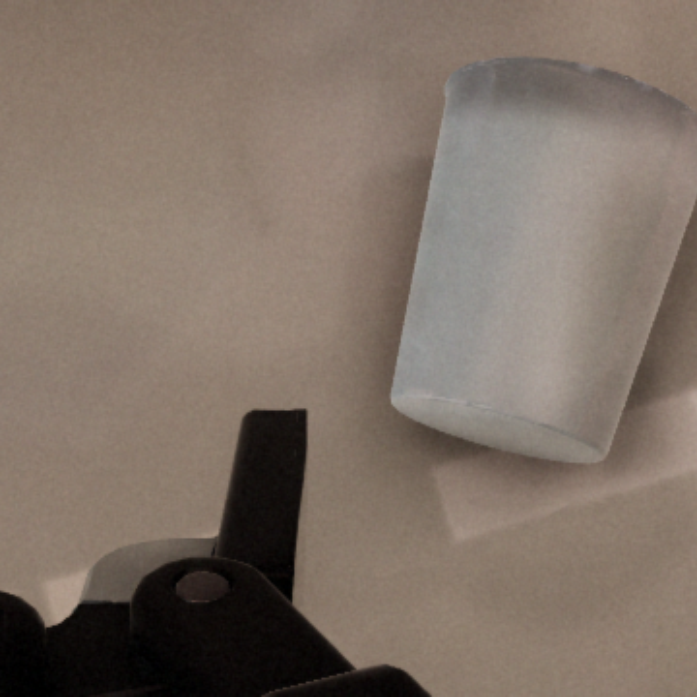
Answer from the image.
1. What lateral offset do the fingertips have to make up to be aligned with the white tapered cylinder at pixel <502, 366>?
0.3 inches to the left or so.
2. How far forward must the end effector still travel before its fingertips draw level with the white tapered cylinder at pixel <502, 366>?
About 1.5 inches along the axis.
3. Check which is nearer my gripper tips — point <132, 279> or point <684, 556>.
Point <684, 556> is the nearer one.
